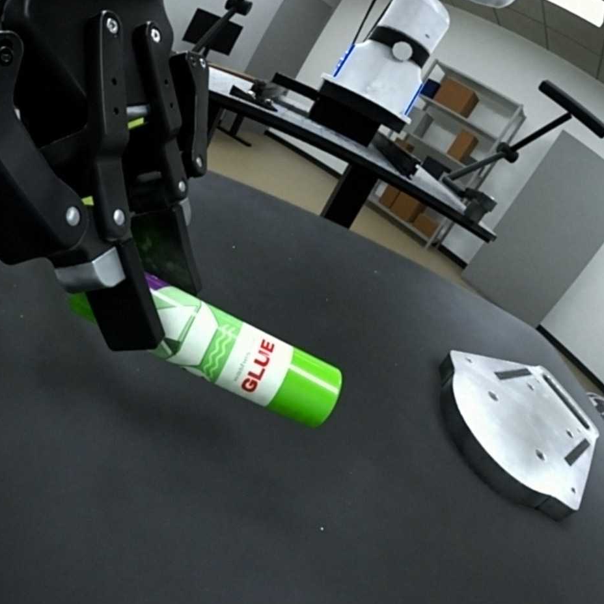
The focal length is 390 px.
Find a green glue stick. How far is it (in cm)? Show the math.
Location: (213, 341)
Endpoints: (190, 372), (221, 310)
Size in pixels = sqrt((221 - 190)^2 + (372 - 310)^2) = 69 px
Actual size: about 2.5 cm
Distance from the camera = focal length * actual size / size in pixels = 390 * 2.5 / 69 = 14.1 cm
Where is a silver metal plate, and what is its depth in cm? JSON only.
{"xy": [532, 452], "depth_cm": 29.4}
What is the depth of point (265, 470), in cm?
18.5
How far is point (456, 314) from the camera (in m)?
0.510
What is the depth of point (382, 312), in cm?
39.2
